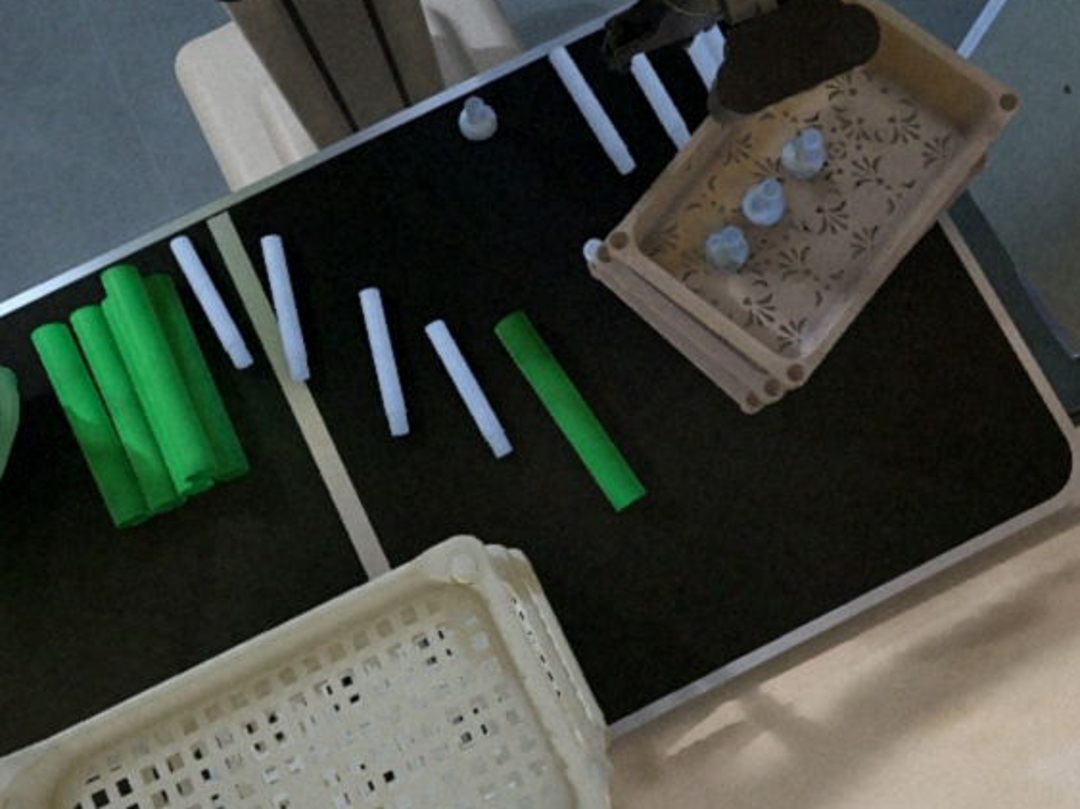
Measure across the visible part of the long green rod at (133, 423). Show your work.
True span ≈ 19.6 cm
Edge pixels: (83, 309), (170, 508)
Apparent span = √((170 - 83)² + (508 - 309)²) = 217 px
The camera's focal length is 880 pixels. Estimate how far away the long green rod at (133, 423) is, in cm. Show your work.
Depth = focal length · true span / apparent span = 880 · 19.6 / 217 = 79.5 cm
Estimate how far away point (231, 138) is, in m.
1.31
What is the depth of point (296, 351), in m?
0.80
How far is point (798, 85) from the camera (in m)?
0.49
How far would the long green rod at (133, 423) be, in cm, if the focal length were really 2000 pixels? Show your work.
Depth = focal length · true span / apparent span = 2000 · 19.6 / 217 = 180.6 cm
